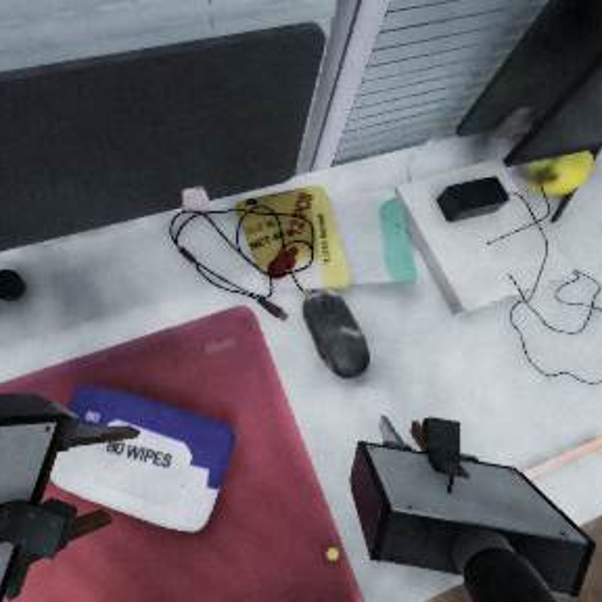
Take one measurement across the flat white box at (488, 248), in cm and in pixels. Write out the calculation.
Actual size ≈ 22.2 cm
Edge pixels: (447, 171), (513, 294)
Size in pixels = sqrt((513 - 447)^2 + (294 - 171)^2) = 140 px
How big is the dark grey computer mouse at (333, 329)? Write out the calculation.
Actual size ≈ 13.1 cm
Edge pixels: (314, 290), (356, 375)
Size in pixels = sqrt((356 - 314)^2 + (375 - 290)^2) = 95 px
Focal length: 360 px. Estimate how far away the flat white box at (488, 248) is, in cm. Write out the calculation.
Depth = focal length * actual size / size in pixels = 360 * 22.2 / 140 = 57.1 cm
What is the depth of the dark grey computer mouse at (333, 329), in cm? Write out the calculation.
Depth = focal length * actual size / size in pixels = 360 * 13.1 / 95 = 49.6 cm
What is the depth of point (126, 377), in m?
0.471
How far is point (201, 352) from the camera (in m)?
0.489
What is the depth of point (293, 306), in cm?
52.2
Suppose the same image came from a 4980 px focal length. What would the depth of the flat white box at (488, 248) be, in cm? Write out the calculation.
Depth = focal length * actual size / size in pixels = 4980 * 22.2 / 140 = 789.7 cm
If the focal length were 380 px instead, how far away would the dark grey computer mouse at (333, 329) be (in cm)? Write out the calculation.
Depth = focal length * actual size / size in pixels = 380 * 13.1 / 95 = 52.4 cm
